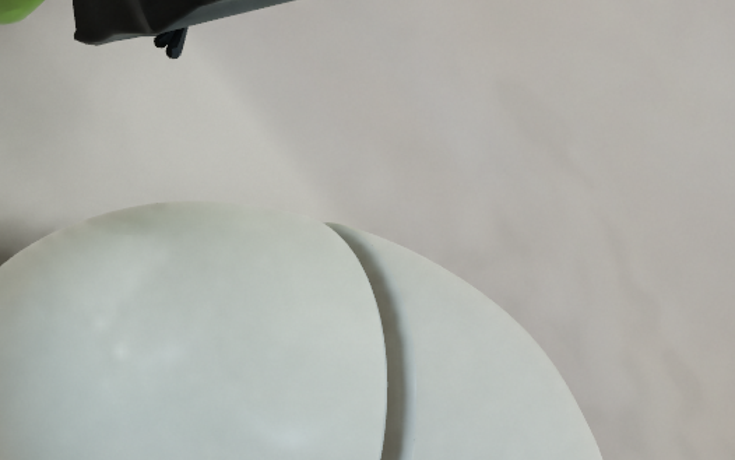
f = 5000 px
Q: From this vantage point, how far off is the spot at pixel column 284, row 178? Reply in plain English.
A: 46.4 cm.
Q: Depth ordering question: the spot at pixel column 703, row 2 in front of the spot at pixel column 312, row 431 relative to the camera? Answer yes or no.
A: No
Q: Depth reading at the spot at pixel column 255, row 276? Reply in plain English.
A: About 40.2 cm from the camera.
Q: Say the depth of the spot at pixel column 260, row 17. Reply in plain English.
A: The spot at pixel column 260, row 17 sits about 47.3 cm away.
